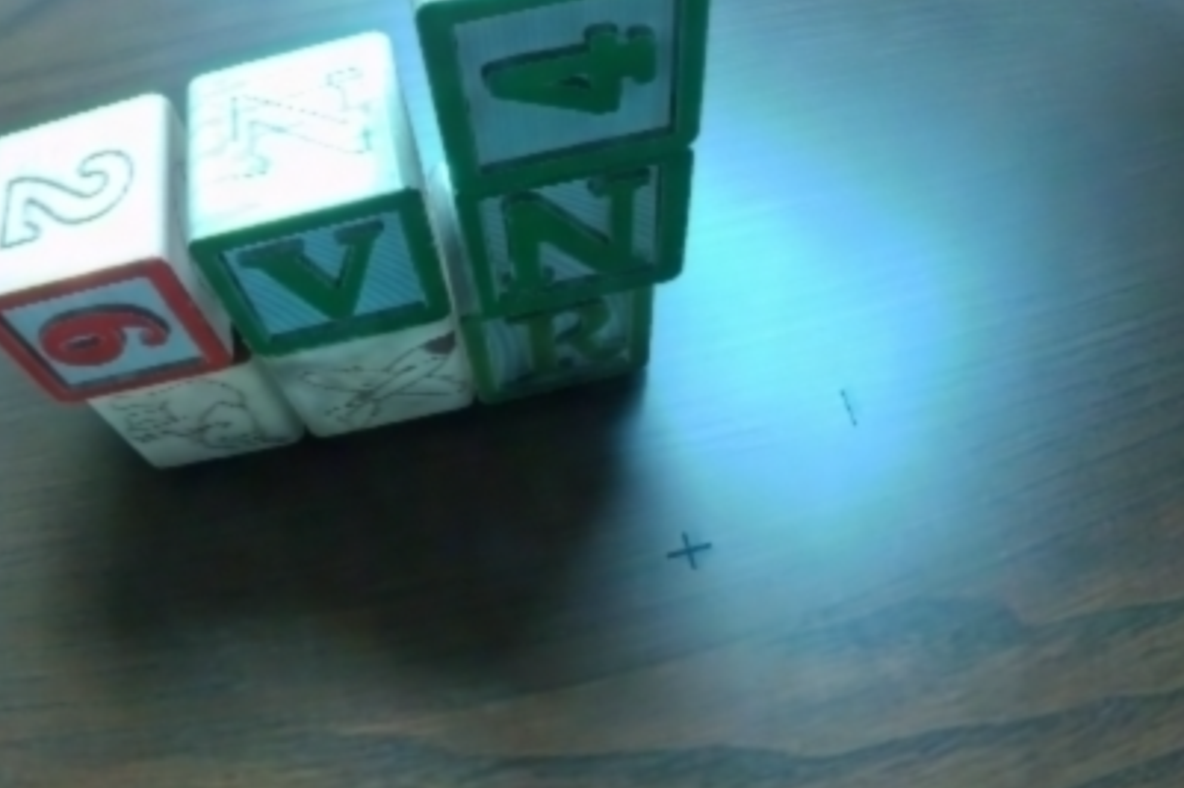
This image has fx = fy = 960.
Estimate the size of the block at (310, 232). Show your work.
Real size ≈ 4.1 cm
Edges: (269, 56), (335, 339)
Size in the image = √((335 - 269)² + (339 - 56)²) = 291 px
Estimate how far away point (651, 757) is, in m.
0.13
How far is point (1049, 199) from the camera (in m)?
0.17
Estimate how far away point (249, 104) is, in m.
0.13
